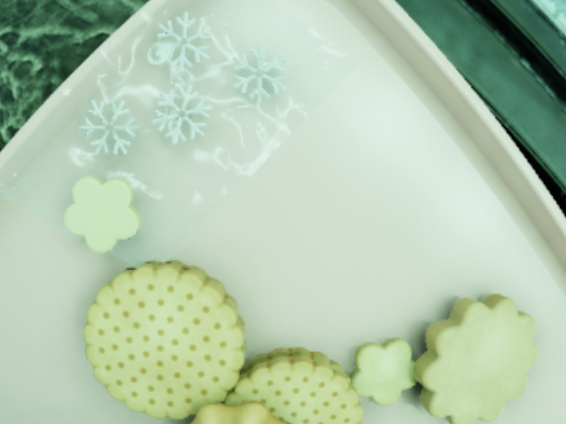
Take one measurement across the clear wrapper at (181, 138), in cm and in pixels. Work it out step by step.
Actual size ≈ 5.2 cm
Edge pixels: (94, 54), (236, 191)
Size in the image = √((236 - 94)² + (191 - 54)²) = 197 px
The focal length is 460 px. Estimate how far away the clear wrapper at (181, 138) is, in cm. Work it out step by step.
Depth = focal length × actual size / size in the image = 460 × 5.2 / 197 = 12.1 cm
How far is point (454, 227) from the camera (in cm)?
12.9
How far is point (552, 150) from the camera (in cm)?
13.1
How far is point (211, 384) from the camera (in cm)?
11.9
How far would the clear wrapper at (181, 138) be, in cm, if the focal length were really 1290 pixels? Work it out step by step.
Depth = focal length × actual size / size in the image = 1290 × 5.2 / 197 = 34.1 cm
